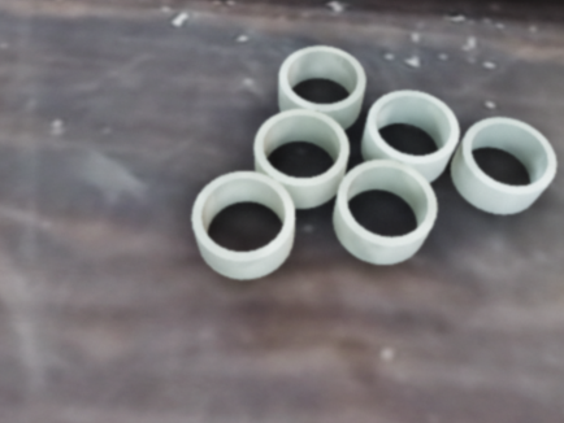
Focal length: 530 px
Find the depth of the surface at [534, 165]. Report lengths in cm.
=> Approx. 12 centimeters.
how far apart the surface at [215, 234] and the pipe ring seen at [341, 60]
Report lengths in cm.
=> Approx. 5 centimeters.
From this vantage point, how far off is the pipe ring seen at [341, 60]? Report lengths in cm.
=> Approx. 13 centimeters.
